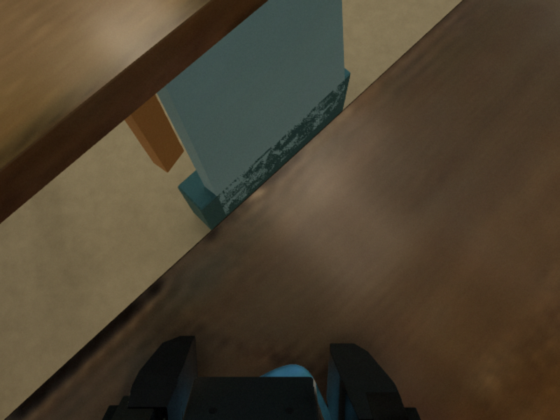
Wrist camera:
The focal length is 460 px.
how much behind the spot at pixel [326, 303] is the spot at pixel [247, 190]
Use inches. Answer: 29
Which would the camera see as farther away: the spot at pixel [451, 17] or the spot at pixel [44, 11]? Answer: spot at pixel [451, 17]
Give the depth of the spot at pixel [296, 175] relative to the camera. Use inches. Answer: 8
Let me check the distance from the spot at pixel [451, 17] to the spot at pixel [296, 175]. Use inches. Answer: 5
